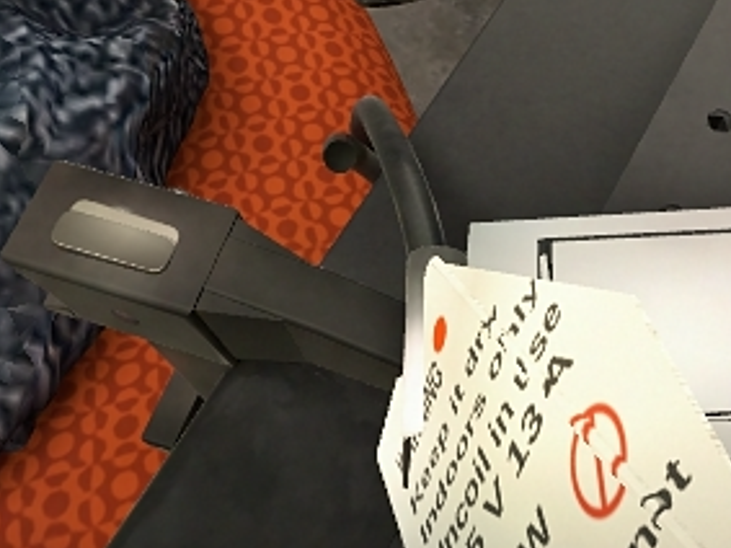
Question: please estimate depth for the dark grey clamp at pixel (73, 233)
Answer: Roughly 133 millimetres.

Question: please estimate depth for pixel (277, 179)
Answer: Roughly 496 millimetres.

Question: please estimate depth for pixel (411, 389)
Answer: Roughly 120 millimetres.

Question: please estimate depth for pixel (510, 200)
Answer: Roughly 179 millimetres.

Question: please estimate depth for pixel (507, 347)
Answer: Roughly 93 millimetres.

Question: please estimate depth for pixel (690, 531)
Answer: Roughly 59 millimetres.

